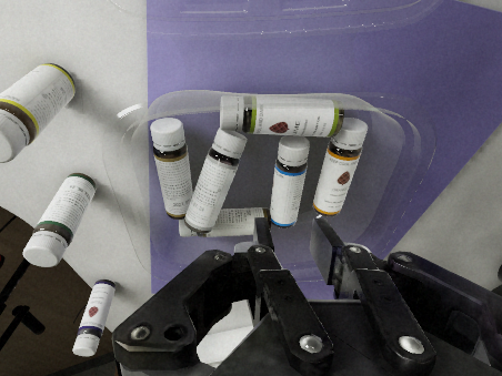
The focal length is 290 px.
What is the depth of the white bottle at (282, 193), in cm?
22.8
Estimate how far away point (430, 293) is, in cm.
11.7
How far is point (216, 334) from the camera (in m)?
0.443
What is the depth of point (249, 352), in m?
0.081
